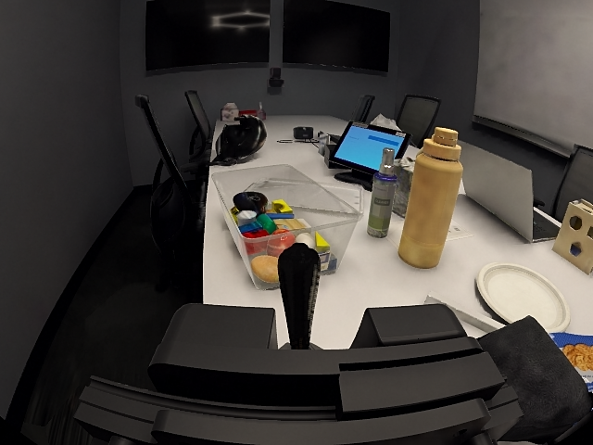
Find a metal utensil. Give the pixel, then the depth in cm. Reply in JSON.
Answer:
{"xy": [301, 302], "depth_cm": 13.4}

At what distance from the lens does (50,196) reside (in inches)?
48.21

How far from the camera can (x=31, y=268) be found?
0.996 meters

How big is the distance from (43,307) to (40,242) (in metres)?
0.346

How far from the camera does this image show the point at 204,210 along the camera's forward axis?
0.938 metres

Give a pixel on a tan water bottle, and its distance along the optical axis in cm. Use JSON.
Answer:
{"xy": [430, 194], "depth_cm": 44.7}

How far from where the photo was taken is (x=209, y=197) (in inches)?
31.84

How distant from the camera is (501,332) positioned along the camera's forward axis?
27.6 cm

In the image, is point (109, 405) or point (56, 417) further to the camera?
point (56, 417)

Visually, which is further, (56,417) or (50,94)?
(50,94)

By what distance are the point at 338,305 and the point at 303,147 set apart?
43.74 inches

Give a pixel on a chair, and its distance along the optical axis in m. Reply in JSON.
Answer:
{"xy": [181, 214], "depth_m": 1.077}

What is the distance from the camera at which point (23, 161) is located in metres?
0.955

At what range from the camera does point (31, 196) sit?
40.57 inches

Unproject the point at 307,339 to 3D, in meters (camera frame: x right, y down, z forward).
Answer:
(0.006, 0.061, 0.140)

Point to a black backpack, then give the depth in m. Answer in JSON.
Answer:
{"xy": [233, 142], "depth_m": 1.110}

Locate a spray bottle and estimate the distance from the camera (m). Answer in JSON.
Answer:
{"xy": [385, 175], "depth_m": 0.555}

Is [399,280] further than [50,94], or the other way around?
[50,94]

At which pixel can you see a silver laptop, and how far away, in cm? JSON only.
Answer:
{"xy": [488, 174], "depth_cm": 68.0}

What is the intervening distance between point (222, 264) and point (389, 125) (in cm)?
129.6

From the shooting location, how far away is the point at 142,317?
4.332 feet

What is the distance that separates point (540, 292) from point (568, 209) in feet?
0.929

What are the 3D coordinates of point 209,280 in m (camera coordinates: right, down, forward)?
(-0.149, 0.100, 0.472)
